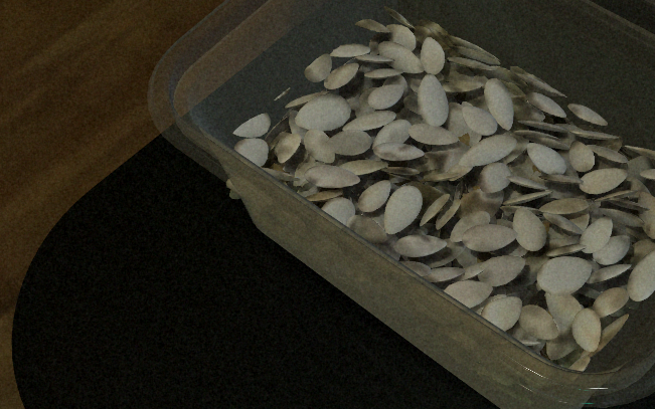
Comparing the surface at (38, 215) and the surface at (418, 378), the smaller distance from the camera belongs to the surface at (418, 378).
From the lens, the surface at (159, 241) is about 43 centimetres away.
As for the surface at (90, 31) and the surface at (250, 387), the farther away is the surface at (90, 31).
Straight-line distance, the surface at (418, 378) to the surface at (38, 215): 98 centimetres.
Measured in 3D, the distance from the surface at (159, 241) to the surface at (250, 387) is 7 centimetres.
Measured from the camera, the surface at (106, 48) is 145 centimetres away.
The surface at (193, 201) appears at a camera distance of 44 centimetres.
